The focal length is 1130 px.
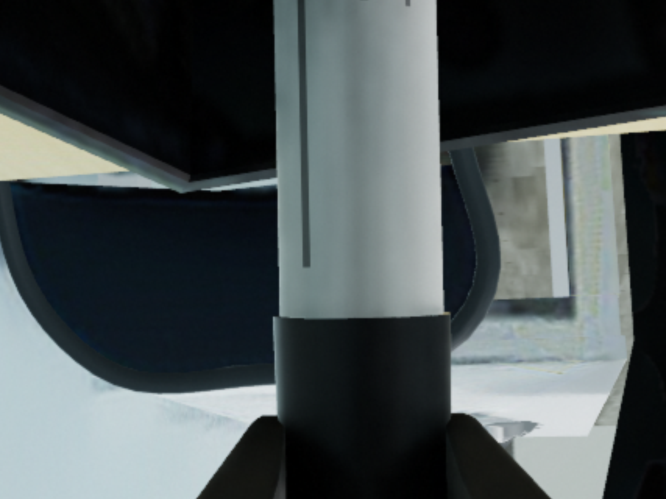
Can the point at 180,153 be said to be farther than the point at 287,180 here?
Yes

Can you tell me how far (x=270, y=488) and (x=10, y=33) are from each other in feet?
0.22

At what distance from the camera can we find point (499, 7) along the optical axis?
14.9 cm

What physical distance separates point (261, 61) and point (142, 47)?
0.02 metres

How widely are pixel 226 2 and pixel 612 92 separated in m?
0.06

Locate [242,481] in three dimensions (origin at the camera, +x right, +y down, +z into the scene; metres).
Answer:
(-0.008, 0.019, 0.094)

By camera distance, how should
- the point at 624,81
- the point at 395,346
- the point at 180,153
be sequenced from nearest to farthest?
the point at 395,346
the point at 624,81
the point at 180,153

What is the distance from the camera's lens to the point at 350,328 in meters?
0.10

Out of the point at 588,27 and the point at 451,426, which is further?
the point at 588,27

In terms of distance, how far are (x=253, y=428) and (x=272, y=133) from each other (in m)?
0.06

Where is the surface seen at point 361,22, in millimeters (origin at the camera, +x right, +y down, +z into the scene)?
(3, -21, 105)

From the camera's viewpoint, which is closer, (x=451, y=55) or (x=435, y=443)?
(x=435, y=443)

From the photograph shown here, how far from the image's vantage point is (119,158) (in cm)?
15.4

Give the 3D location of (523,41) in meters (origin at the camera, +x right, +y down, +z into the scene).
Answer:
(0.024, -0.027, 0.147)

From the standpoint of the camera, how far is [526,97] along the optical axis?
14.5cm

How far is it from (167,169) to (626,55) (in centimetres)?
6.4

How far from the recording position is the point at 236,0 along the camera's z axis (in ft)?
0.55

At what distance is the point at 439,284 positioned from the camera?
109 millimetres

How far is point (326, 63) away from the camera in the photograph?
0.10 m

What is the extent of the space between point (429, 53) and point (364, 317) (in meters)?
0.03

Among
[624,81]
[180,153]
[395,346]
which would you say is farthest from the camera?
[180,153]

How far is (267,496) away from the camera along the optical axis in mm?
91

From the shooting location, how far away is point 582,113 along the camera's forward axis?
0.464ft
